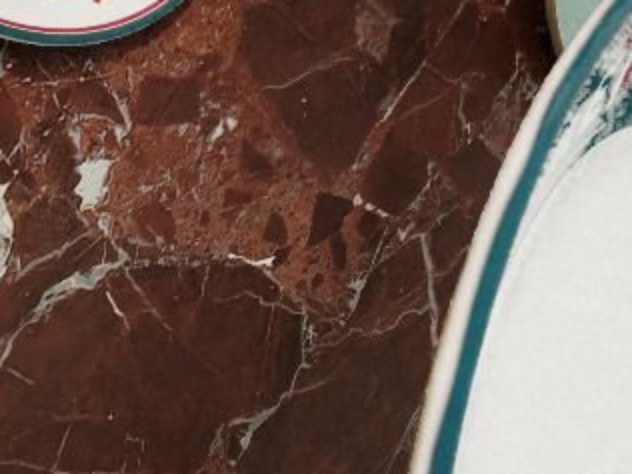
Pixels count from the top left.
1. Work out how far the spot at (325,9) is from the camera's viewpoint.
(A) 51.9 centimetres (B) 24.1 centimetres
A
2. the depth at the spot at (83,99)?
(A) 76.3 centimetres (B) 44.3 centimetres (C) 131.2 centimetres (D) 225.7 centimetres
B
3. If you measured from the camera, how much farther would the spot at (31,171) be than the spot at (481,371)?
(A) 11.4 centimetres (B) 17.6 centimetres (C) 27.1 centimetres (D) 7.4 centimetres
C
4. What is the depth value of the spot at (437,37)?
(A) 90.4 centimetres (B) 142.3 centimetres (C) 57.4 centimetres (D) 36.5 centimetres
C
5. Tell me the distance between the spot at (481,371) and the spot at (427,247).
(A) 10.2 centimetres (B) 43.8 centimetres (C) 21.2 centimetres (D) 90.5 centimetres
B
